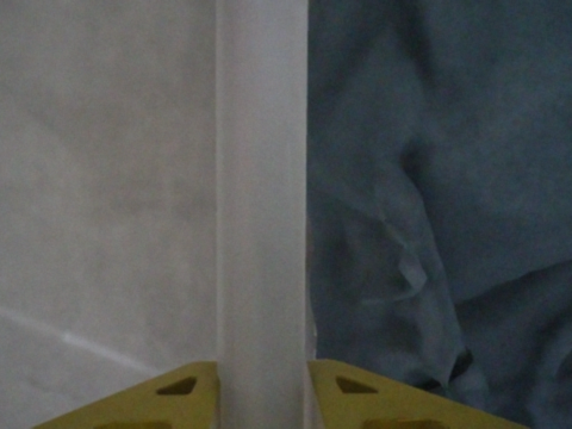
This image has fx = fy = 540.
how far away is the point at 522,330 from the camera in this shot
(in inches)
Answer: 7.9in.
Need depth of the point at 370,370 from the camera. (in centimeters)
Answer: 15.9cm.
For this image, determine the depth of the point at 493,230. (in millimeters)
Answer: 183mm.
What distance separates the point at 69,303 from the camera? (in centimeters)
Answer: 20.0cm.
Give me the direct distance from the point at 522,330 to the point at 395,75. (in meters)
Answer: 0.108m.
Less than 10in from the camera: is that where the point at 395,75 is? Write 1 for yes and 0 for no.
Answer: 1
